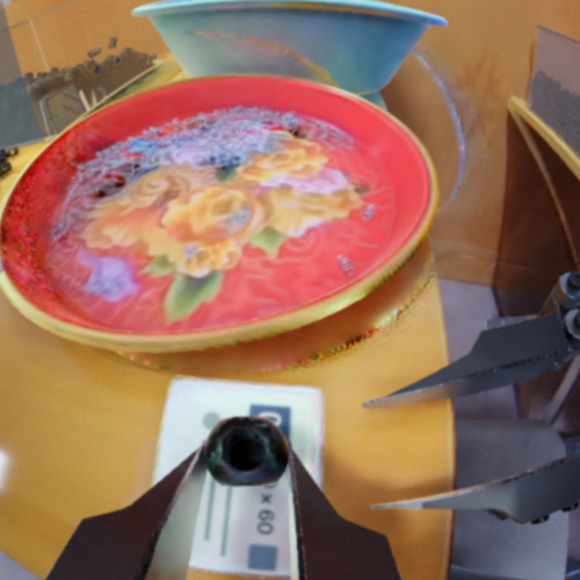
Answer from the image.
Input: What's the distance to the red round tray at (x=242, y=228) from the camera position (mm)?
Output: 138 mm
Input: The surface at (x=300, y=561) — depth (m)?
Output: 0.029 m
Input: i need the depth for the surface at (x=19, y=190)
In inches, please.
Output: 4.9 in
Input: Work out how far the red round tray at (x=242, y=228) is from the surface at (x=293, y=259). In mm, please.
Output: 28 mm
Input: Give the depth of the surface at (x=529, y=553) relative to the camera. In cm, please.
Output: 21.0 cm
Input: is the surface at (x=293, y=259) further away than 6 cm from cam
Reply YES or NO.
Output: YES
